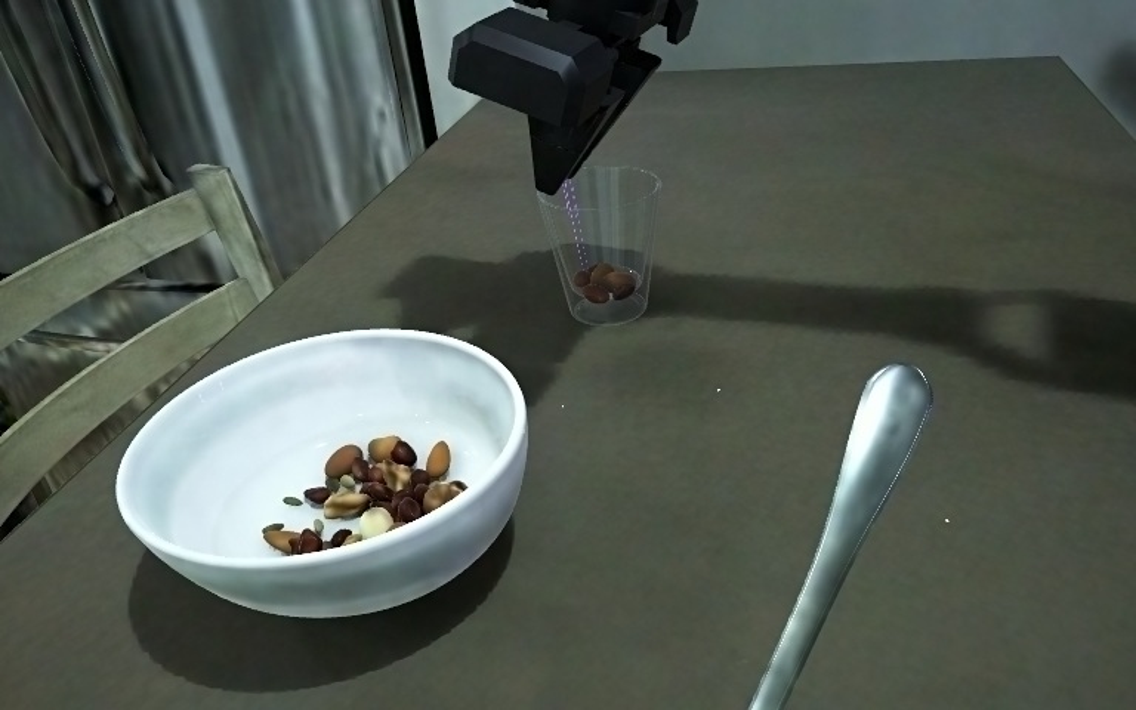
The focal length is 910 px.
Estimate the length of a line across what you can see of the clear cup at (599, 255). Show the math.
Physical size ~ 10.3 cm
Edges: (599, 165), (599, 325)
Size in the image = 325 - 165 = 160 px
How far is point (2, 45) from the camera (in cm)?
106.4
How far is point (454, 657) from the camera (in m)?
0.357
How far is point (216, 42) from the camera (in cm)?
106.0
